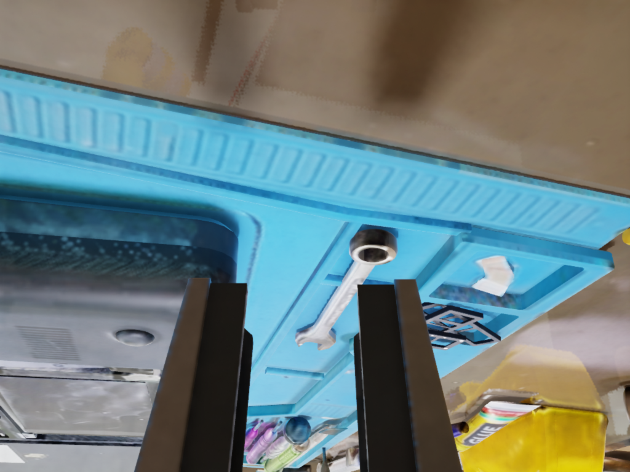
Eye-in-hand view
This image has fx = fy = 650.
viewer distance to the white scrap located at x=504, y=276 (metres): 0.224
the surface at x=296, y=82-the purple precision screwdriver located at x=255, y=454 closer to camera: surface at x=296, y=82
range offset the surface at x=561, y=310 behind the surface at x=146, y=244 (metres): 0.078
